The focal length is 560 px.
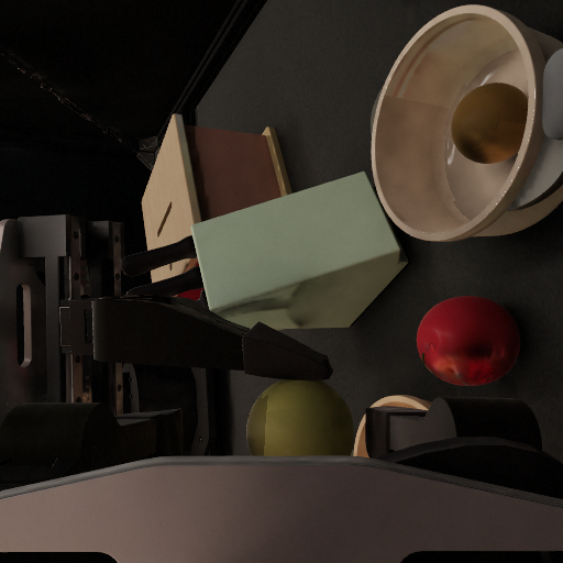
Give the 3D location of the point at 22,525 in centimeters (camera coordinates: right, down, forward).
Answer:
(-3.5, 3.3, 7.7)

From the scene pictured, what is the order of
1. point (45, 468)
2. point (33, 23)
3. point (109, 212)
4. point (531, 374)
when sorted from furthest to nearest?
point (109, 212), point (33, 23), point (531, 374), point (45, 468)

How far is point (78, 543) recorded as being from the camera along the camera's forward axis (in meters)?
0.08

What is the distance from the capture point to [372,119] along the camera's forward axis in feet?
1.16

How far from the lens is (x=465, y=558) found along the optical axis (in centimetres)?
9.3

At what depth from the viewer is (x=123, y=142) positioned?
899 mm

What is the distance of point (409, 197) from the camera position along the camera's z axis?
0.34 meters

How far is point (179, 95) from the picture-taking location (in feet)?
2.73

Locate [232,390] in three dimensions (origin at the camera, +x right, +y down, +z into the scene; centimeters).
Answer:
(-6.0, 13.5, 69.1)

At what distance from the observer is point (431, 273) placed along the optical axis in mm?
376

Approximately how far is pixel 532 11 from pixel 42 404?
315mm

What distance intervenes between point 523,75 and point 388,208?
0.332ft

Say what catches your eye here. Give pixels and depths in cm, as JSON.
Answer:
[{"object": "red round toy", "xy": [479, 349], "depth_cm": 28.8}, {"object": "golden-brown round toy", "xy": [488, 108], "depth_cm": 28.1}, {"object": "knife", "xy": [174, 251], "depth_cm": 40.9}]

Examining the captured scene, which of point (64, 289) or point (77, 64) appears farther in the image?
point (77, 64)

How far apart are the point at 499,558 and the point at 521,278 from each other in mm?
244

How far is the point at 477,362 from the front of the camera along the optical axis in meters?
0.29

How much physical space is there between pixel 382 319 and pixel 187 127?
27.1 cm

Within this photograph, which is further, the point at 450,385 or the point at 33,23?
the point at 33,23
